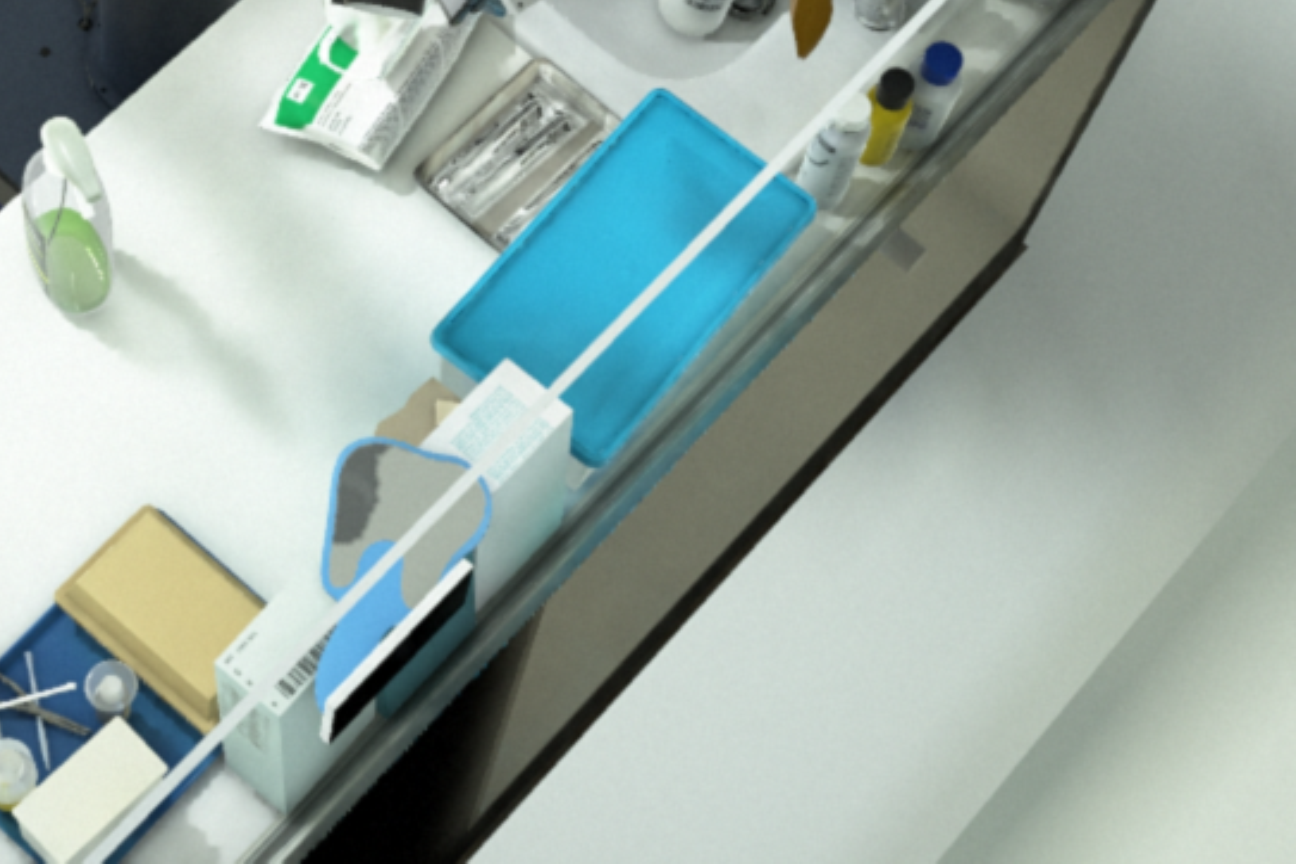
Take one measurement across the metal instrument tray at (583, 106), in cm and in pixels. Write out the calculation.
Physical size ≈ 18.1 cm
Opposite edges: (455, 214), (577, 81)
Size in pixels = √((577 − 455)² + (214 − 81)²) = 180 px
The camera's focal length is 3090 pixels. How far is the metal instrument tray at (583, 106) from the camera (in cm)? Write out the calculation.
Depth = focal length × physical size ÷ size in pixels = 3090 × 18.1 ÷ 180 = 310.7 cm
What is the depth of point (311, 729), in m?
2.505
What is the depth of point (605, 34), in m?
3.121
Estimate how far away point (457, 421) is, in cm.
256.0
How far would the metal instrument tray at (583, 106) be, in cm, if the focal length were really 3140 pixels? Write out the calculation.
Depth = focal length × physical size ÷ size in pixels = 3140 × 18.1 ÷ 180 = 315.7 cm
